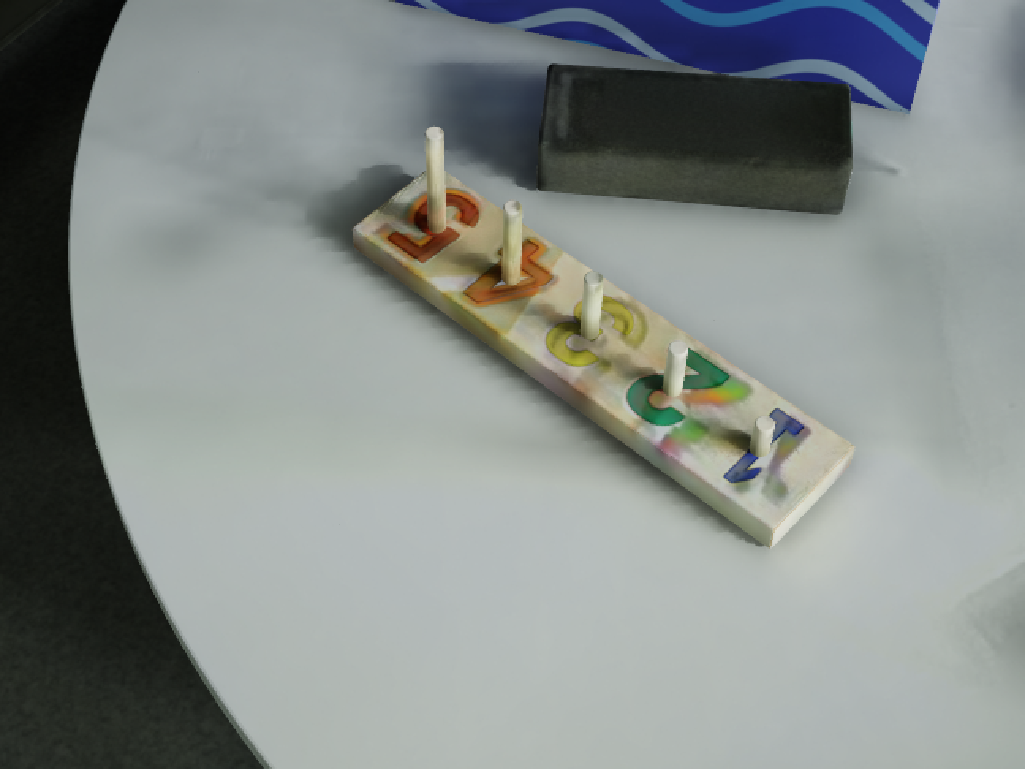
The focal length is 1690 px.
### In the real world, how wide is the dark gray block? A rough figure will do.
0.06 metres

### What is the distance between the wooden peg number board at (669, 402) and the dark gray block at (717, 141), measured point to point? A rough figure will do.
0.12 metres

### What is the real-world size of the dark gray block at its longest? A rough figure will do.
0.13 metres

